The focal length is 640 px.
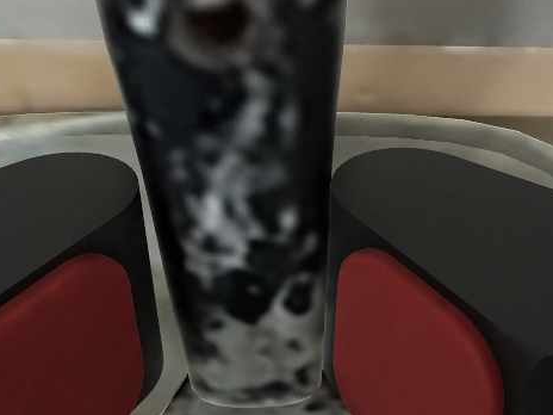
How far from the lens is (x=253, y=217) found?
10.0 centimetres

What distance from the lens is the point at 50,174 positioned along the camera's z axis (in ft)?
0.327

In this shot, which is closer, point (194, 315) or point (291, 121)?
point (291, 121)

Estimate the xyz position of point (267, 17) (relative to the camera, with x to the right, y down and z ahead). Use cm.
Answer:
(-0.1, -2.4, 8.2)

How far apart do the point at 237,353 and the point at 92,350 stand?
0.114 ft

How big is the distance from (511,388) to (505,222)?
0.025 meters

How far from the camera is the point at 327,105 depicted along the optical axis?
0.301ft

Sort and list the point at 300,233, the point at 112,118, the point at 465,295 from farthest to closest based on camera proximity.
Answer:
the point at 112,118 > the point at 300,233 > the point at 465,295

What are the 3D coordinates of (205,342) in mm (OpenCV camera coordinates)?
(-13, 25, 118)

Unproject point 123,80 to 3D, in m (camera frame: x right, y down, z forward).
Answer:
(-0.022, -0.018, 0.090)

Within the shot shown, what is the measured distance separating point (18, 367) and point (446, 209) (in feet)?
0.199

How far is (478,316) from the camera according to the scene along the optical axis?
7.3 cm

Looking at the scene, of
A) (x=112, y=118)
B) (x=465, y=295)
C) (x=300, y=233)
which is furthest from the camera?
(x=112, y=118)

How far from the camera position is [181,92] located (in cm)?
8.8

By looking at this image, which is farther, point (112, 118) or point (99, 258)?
point (112, 118)

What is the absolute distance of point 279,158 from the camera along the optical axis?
94 mm

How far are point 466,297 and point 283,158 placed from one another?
0.034 m

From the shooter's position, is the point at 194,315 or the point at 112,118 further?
the point at 112,118

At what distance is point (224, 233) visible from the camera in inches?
4.00

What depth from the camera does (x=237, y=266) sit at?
0.106 m

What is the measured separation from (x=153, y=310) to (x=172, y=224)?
0.016 m

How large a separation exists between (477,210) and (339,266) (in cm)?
2.2

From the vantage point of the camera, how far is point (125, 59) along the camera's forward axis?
8.7cm
